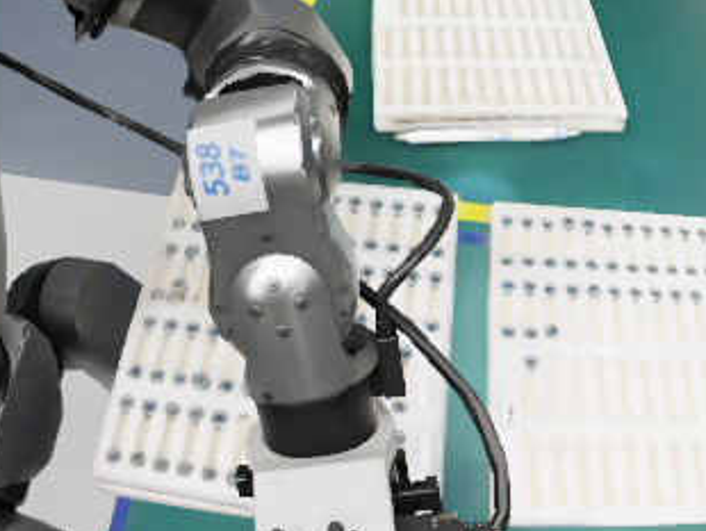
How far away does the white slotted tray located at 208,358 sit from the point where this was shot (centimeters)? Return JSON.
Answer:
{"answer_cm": 47.7}
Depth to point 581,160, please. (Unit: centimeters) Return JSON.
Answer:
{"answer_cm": 57.4}
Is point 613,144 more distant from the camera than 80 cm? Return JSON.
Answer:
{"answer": false}
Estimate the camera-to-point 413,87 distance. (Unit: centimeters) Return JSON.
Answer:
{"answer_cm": 59.5}
